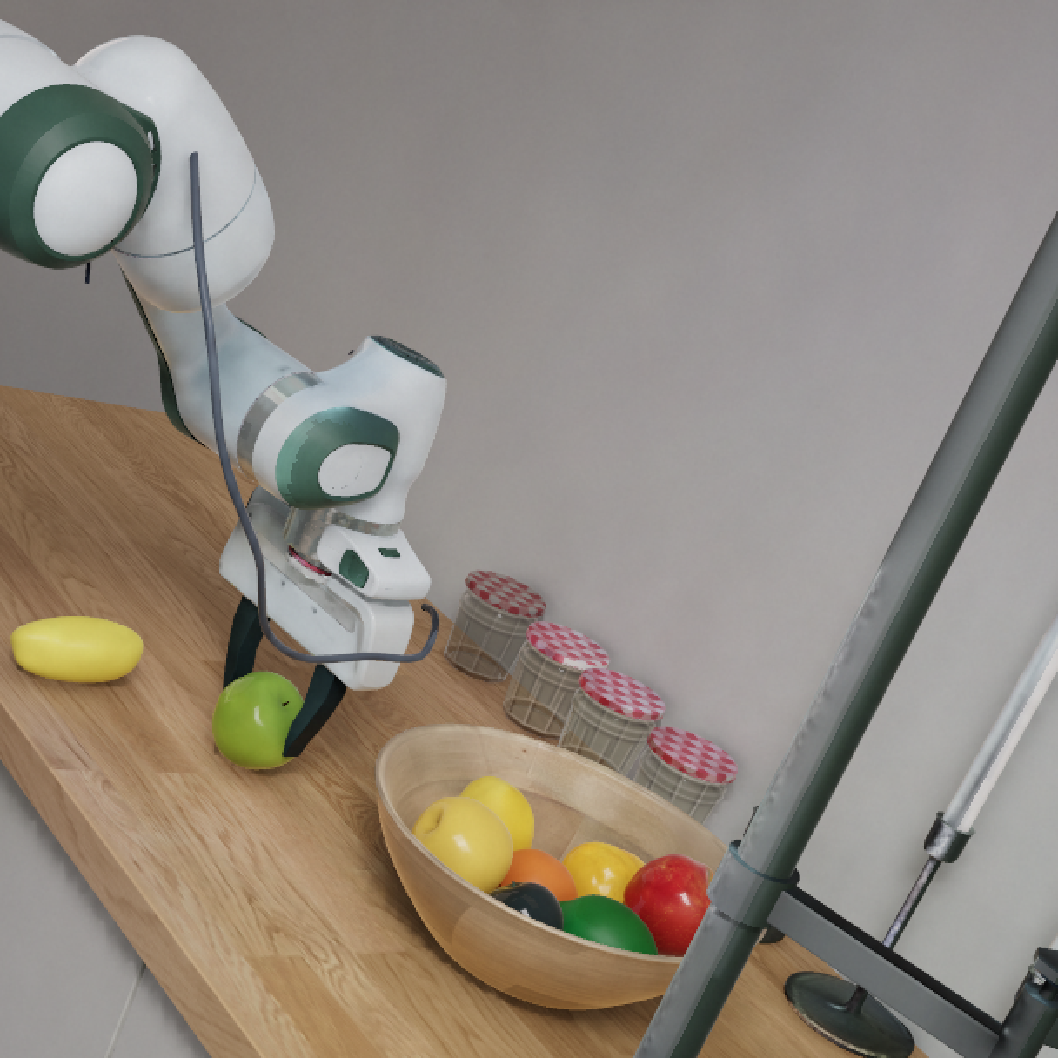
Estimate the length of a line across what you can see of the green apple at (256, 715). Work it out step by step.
True size: about 8.3 cm
Edge pixels: (247, 768), (265, 671)
Size in pixels = sqrt((265 - 247)^2 + (768 - 671)^2) = 99 px
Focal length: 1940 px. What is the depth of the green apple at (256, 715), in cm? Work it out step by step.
Depth = focal length * true size / size in pixels = 1940 * 8.3 / 99 = 162.6 cm
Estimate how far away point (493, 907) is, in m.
1.349
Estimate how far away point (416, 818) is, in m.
1.535
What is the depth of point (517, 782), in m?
1.615
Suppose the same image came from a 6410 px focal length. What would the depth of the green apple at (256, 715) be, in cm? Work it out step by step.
Depth = focal length * true size / size in pixels = 6410 * 8.3 / 99 = 537.4 cm
